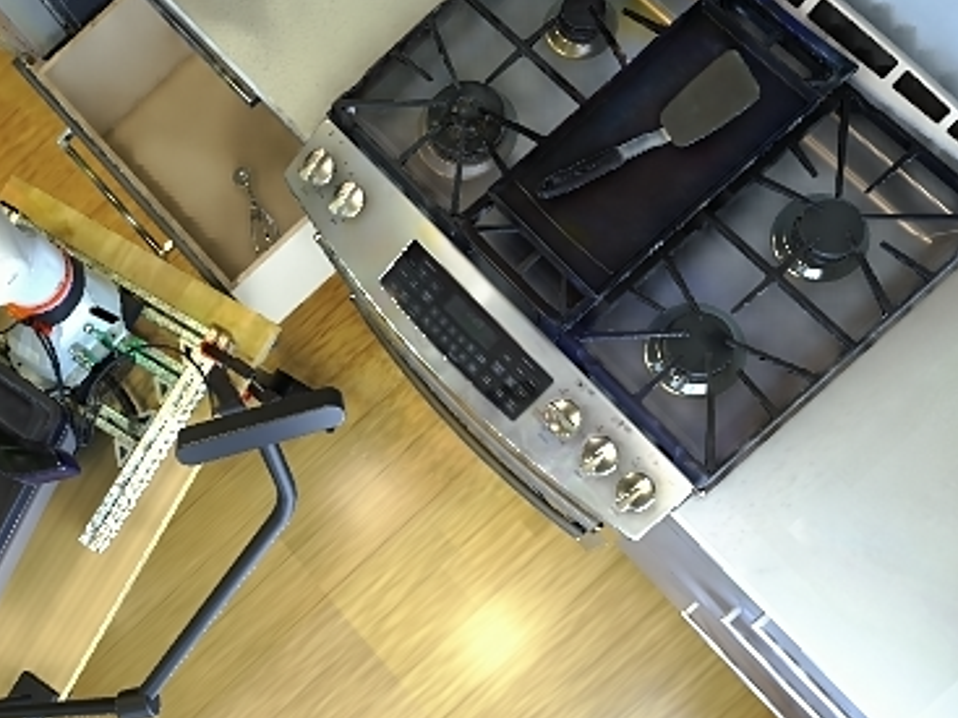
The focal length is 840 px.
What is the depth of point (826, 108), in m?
1.134
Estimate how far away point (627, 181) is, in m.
1.132
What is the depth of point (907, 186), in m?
1.134
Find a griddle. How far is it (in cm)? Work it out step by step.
Position in the image: (638, 194)
Edge pixels: (503, 278), (796, 18)
Apparent size = √((796 − 503)² + (278 − 18)²) = 392 px
Actual size ≈ 53.0 cm
Distance = focal length × actual size ÷ apparent size = 840 × 53.0 ÷ 392 = 113.6 cm
